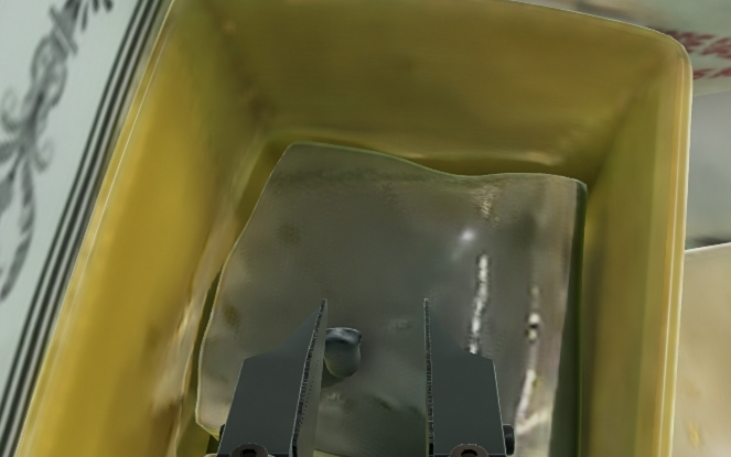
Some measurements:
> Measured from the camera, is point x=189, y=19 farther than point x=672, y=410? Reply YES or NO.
YES.
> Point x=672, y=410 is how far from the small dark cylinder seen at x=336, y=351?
9.5 centimetres.
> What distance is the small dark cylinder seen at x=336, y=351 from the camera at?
28.6 centimetres.
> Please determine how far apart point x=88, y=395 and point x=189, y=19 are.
11.4 centimetres.
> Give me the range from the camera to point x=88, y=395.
27.0 centimetres.
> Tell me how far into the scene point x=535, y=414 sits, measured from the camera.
29.5 centimetres.
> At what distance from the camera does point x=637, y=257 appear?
27.0 centimetres.
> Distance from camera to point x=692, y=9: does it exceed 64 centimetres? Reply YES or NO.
NO.
